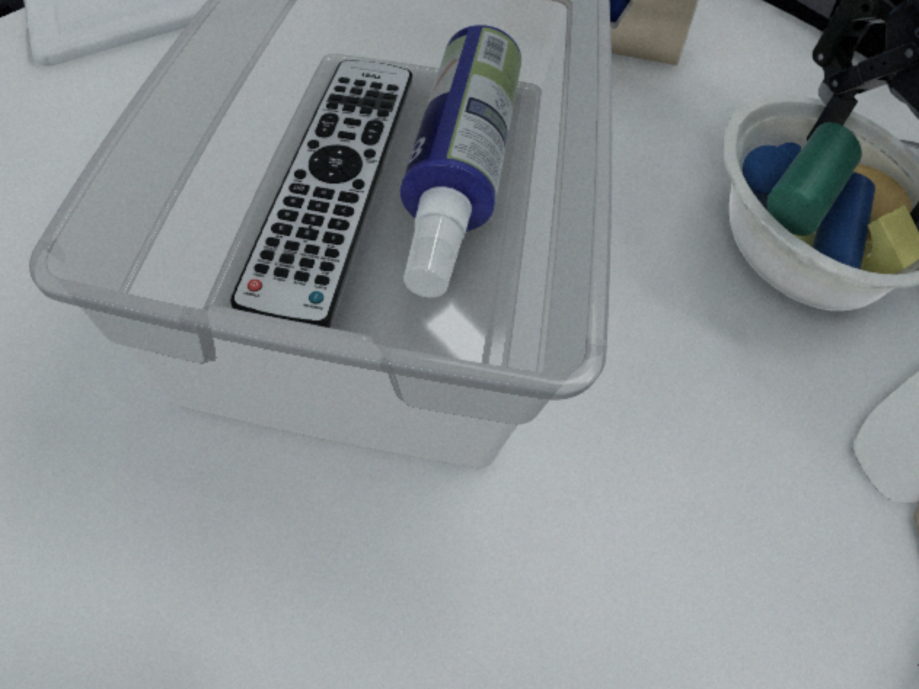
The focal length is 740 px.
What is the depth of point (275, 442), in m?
0.320
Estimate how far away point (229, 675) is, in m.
0.249
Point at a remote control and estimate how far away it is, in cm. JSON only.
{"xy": [328, 236], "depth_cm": 36.7}
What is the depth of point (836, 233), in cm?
36.2
